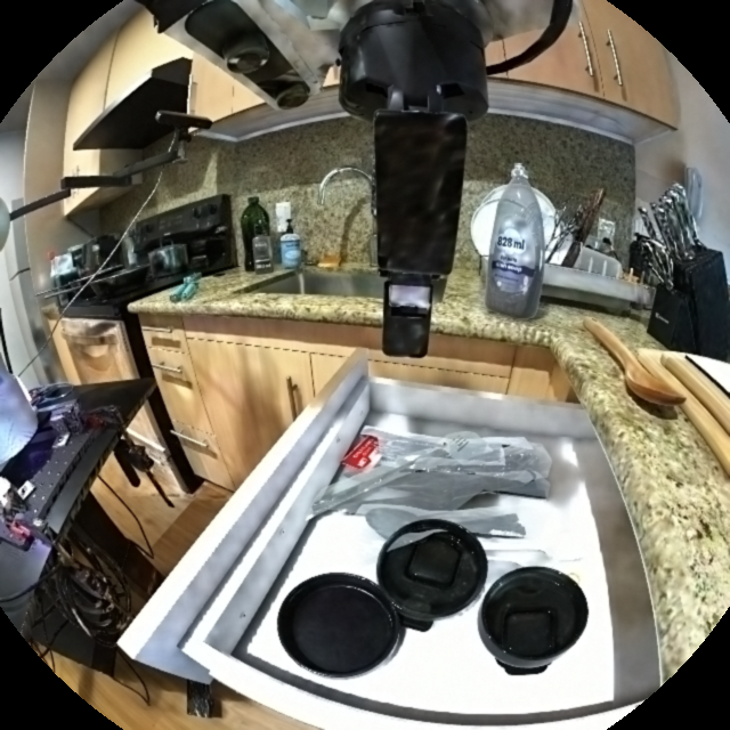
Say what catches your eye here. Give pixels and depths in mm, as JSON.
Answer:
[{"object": "frying pan", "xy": [108, 289], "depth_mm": 769}, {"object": "smaller wooden cutting board", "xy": [694, 381], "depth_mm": 203}, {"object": "black lid", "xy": [340, 635], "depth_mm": 170}, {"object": "grey dish rack", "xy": [581, 289], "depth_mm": 528}, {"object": "blue soap dispenser", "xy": [288, 243], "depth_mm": 971}]

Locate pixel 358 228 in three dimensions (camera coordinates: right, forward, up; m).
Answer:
(-0.023, 1.036, 0.503)

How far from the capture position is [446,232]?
0.294 ft

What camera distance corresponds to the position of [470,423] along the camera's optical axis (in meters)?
0.420

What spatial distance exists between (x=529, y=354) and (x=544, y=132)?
0.843m

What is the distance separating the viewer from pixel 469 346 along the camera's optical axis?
0.518 m

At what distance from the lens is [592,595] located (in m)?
0.164

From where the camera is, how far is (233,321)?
0.661m

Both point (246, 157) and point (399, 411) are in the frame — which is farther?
point (246, 157)

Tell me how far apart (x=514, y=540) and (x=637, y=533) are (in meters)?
0.134

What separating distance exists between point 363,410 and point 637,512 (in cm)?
35.8

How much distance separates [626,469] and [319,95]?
1.121 meters

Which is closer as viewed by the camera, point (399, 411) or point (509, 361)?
point (399, 411)

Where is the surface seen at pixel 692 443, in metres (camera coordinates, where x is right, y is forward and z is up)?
(0.324, 0.162, -0.077)

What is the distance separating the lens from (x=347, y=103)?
10.5 centimetres

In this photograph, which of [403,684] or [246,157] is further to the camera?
[246,157]

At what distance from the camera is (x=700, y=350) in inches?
12.49

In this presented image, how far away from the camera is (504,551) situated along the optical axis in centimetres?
23.4
